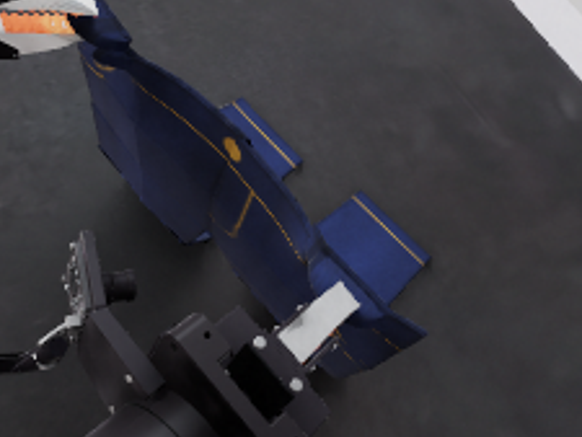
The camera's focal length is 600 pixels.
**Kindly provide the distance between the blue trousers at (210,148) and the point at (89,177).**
31.8cm

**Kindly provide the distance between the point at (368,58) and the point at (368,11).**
9.9cm

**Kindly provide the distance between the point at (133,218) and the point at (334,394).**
26.9cm

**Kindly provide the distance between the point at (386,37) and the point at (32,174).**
52.7cm

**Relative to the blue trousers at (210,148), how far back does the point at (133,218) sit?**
26.7cm

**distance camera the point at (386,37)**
87.0cm

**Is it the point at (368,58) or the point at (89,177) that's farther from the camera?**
the point at (368,58)

